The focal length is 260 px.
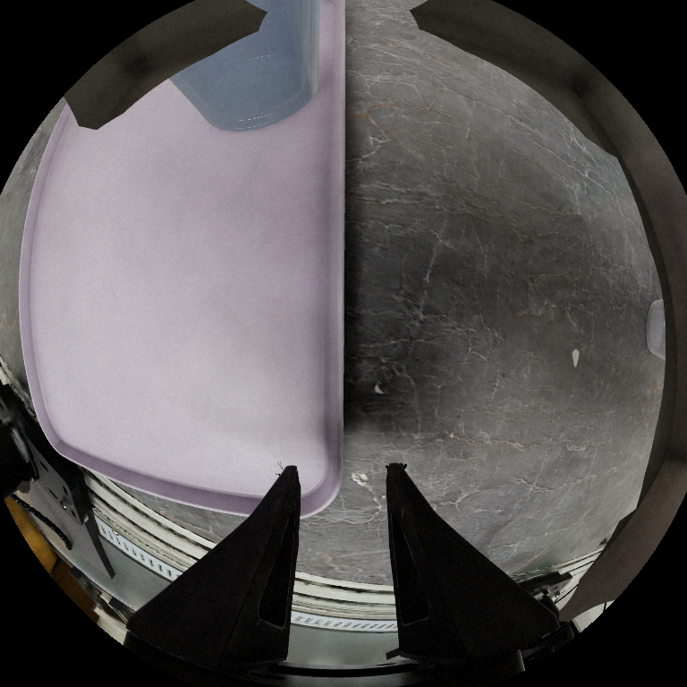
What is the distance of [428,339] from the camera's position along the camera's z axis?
0.12 meters

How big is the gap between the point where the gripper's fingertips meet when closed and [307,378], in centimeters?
4.6

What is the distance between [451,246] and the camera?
10.9cm

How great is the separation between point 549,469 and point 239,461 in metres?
0.21

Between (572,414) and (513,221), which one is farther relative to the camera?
(572,414)

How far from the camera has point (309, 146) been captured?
95 millimetres

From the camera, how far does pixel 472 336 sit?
0.382 ft

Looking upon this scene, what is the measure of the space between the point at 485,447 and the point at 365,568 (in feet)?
0.42

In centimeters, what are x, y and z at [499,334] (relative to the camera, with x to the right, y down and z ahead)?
(8.1, -0.5, 11.7)

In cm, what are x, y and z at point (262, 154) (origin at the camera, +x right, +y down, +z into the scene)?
(-3.8, -9.0, 9.5)

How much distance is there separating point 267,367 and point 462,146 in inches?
6.02

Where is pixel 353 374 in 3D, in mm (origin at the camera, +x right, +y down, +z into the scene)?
(5, 14, 117)

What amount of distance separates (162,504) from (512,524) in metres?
0.27

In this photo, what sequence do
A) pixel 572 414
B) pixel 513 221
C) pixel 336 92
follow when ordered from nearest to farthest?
pixel 336 92 < pixel 513 221 < pixel 572 414

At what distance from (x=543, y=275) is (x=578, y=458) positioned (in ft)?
0.52

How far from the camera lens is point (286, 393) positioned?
113mm

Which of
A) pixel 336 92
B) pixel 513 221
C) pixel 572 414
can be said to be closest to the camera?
pixel 336 92

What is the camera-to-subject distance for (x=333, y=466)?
4.44 inches

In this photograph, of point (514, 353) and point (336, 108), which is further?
point (514, 353)

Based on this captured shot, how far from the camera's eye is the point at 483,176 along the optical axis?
103mm

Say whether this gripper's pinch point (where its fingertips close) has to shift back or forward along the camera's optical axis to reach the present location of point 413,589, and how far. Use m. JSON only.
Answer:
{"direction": "back", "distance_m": 0.034}

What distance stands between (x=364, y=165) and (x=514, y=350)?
12.2 centimetres

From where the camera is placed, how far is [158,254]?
0.10 m

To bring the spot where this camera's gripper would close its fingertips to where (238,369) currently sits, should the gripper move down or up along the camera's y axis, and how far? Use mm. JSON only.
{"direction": "up", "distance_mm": 42}

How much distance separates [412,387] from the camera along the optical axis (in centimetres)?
11.9

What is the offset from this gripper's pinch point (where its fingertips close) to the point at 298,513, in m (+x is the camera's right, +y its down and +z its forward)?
(-0.016, 0.011, -0.009)
